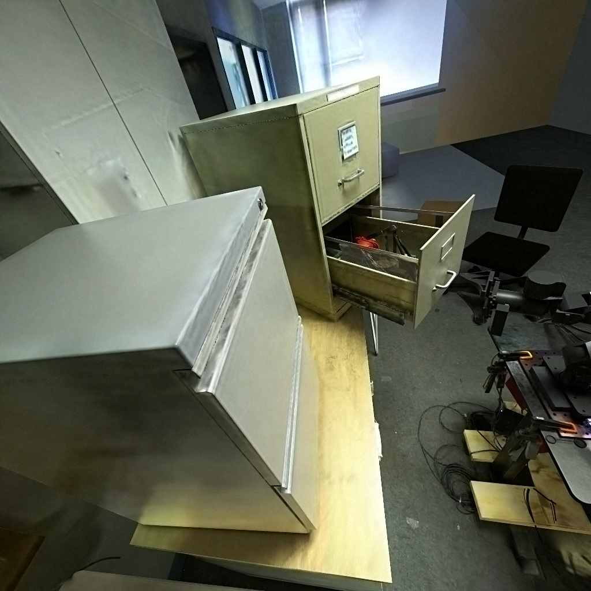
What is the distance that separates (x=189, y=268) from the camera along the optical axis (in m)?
0.30

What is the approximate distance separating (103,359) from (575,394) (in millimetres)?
1151

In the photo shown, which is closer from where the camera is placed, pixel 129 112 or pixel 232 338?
pixel 232 338

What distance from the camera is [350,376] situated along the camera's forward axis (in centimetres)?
91.8

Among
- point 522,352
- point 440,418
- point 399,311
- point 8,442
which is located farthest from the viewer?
point 440,418

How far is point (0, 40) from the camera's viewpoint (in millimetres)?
549

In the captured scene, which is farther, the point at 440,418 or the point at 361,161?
the point at 440,418

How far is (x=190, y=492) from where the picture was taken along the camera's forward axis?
469 millimetres

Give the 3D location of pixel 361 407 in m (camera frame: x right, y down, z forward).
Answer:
(0.206, 0.349, 0.828)

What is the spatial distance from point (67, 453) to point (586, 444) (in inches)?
46.80

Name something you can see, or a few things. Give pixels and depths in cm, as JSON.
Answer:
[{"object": "paper note", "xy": [347, 141], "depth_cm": 81.8}, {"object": "tripod", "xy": [387, 232], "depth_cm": 90.5}, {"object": "clear bag", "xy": [362, 256], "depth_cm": 85.7}, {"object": "chair", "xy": [534, 206], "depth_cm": 184.7}, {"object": "grey cabinet", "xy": [103, 381], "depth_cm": 24.3}]

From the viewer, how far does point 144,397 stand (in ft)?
0.85

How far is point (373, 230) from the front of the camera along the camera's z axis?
115.1cm

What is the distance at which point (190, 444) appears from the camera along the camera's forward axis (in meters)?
0.33

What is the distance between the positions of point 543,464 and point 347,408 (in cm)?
114.2

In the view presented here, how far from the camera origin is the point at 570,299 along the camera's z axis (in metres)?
0.66

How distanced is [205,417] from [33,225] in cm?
77.7

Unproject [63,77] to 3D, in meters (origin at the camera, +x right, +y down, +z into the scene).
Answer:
(-0.588, -0.551, 0.671)
